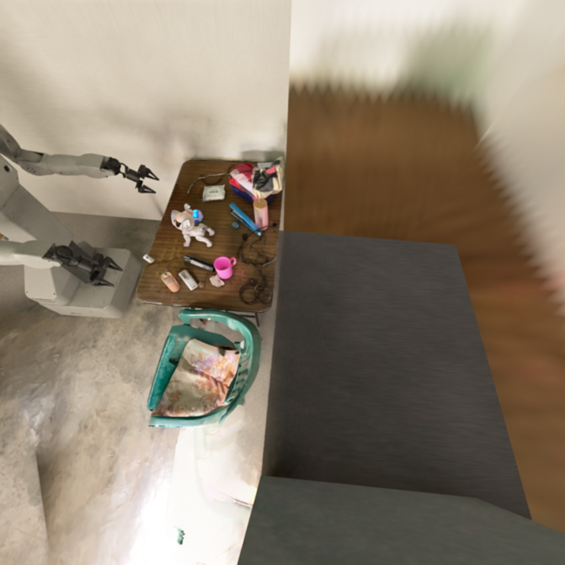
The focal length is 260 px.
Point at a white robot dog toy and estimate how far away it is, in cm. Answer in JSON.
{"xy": [189, 230], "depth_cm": 138.5}
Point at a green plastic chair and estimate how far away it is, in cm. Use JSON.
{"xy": [174, 341], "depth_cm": 137.4}
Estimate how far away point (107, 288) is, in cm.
183.2
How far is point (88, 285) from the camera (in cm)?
184.2
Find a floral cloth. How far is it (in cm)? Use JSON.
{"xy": [204, 367], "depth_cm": 133.4}
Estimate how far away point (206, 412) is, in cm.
121.4
